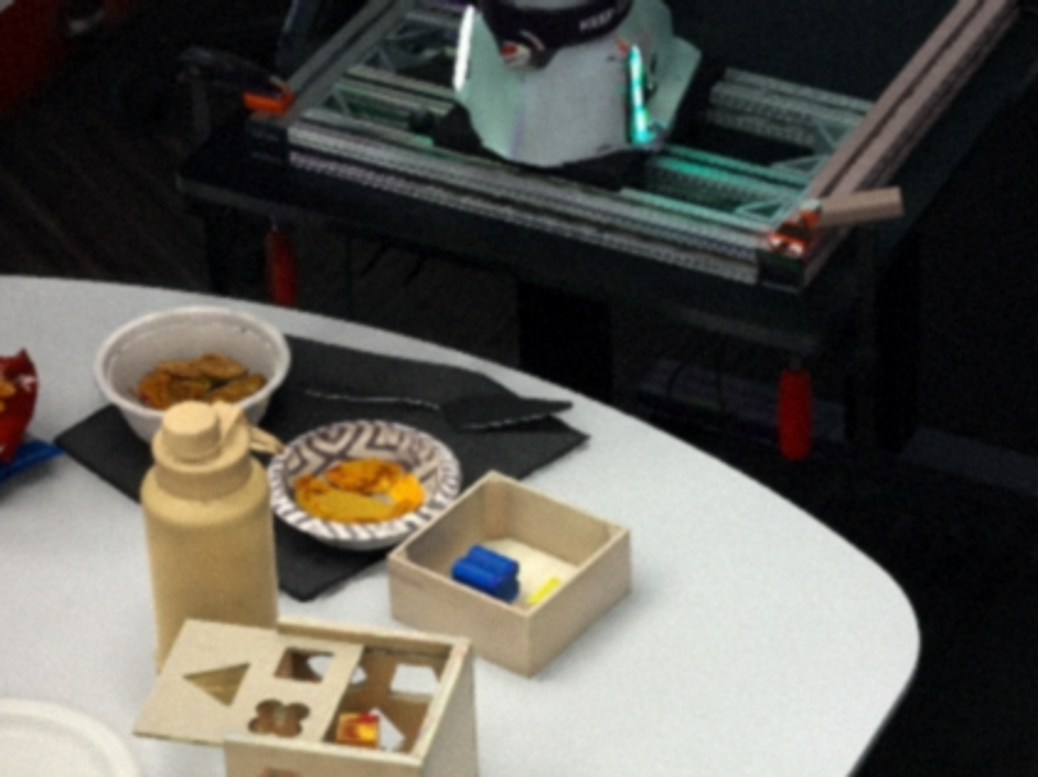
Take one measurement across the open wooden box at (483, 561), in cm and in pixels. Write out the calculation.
Actual size ≈ 15.5 cm
Edge pixels: (416, 531), (603, 614)
Size in the image = √((603 − 416)² + (614 − 531)²) = 205 px
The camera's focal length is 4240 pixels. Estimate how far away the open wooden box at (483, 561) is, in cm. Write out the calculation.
Depth = focal length × actual size ÷ size in the image = 4240 × 15.5 ÷ 205 = 320.6 cm
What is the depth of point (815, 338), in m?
3.34
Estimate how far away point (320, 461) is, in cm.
333.2
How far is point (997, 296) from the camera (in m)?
4.88
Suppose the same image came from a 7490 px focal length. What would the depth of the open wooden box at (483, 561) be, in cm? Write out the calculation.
Depth = focal length × actual size ÷ size in the image = 7490 × 15.5 ÷ 205 = 566.3 cm
